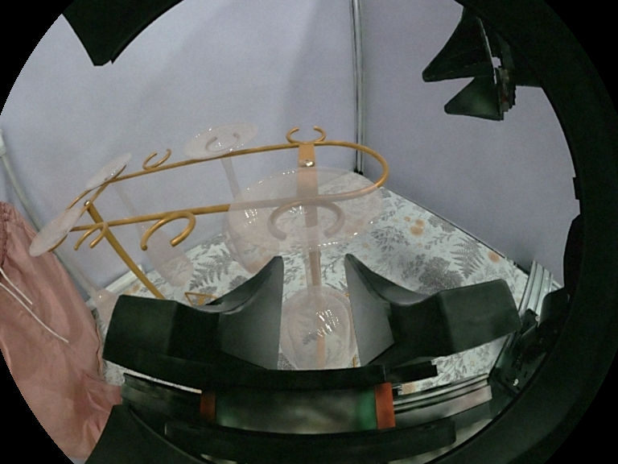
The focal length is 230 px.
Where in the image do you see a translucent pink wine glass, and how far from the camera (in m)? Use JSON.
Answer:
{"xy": [277, 219], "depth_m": 0.094}

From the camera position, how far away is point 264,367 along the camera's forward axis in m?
0.089

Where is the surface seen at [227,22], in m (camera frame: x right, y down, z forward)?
(-0.193, -0.496, 0.351)

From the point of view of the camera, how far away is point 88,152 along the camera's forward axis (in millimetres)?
314

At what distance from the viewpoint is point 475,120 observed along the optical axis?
17.20 inches

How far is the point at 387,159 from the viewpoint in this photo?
2.524 ft

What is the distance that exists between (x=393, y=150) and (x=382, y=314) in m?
0.775

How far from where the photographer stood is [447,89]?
45.1cm

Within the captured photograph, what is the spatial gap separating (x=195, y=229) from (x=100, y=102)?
433mm

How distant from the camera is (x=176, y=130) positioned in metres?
0.437

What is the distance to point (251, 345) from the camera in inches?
2.97

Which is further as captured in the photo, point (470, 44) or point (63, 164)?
point (63, 164)

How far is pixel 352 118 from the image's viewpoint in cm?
75.5

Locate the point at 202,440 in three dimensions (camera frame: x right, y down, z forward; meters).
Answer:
(-0.017, 0.033, 0.022)

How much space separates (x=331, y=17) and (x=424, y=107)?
404 millimetres

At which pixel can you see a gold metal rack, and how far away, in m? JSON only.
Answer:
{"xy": [303, 155], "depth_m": 0.158}

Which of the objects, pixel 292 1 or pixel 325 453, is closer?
pixel 325 453

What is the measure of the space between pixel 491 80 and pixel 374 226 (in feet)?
1.502

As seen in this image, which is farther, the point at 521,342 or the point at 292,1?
the point at 292,1
